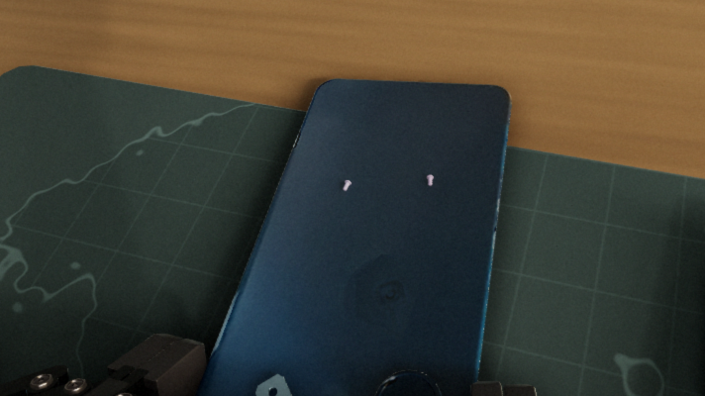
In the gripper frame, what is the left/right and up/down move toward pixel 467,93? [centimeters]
0.9 to the left and 6.8 up
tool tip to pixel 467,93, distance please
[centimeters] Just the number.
11.1
